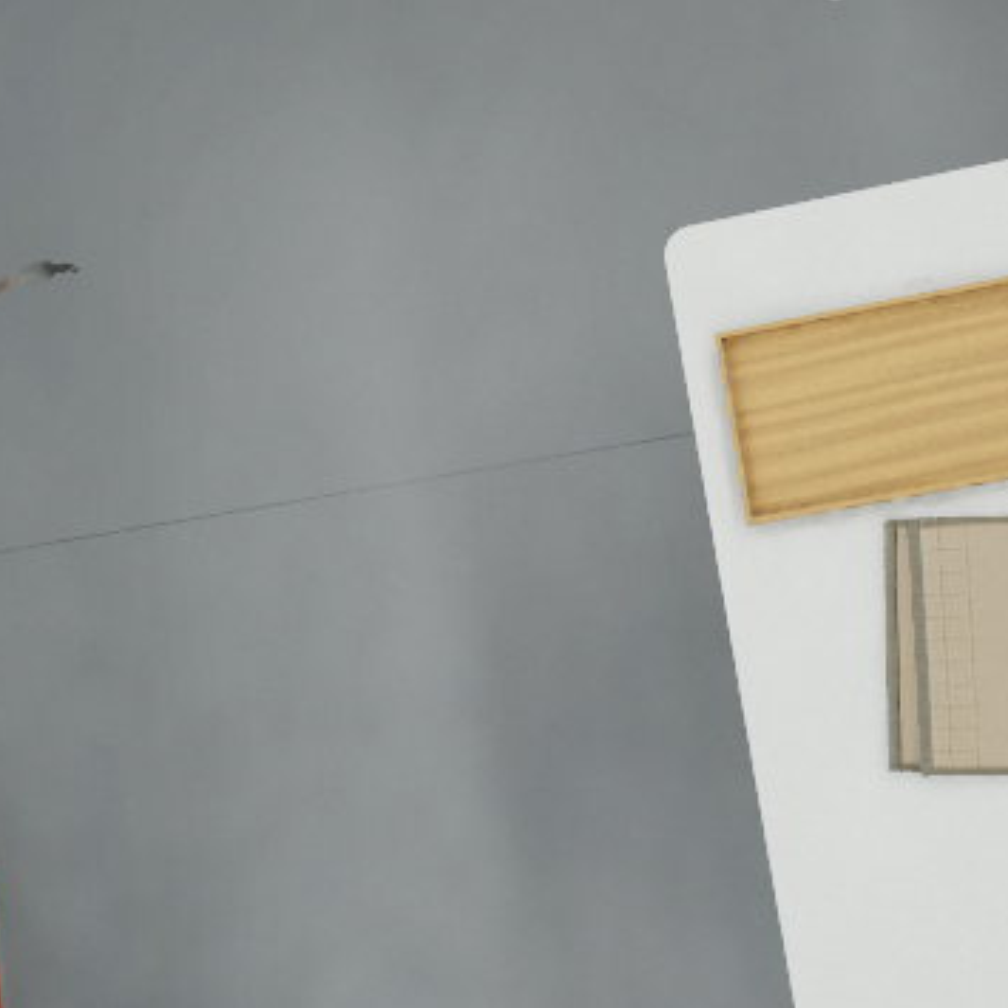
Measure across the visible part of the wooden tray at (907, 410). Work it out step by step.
Physical size ~ 24.2 cm
Opposite edges: (904, 303), (937, 483)
Apparent size = sqrt((937 - 904)**2 + (483 - 303)**2) = 183 px
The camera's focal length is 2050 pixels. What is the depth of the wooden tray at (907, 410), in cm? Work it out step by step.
Distance = focal length * physical size / apparent size = 2050 * 24.2 / 183 = 271.1 cm
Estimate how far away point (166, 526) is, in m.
3.710
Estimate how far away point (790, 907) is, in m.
2.664
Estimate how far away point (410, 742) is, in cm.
359.5
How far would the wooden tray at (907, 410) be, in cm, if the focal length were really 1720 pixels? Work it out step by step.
Distance = focal length * physical size / apparent size = 1720 * 24.2 / 183 = 227.5 cm
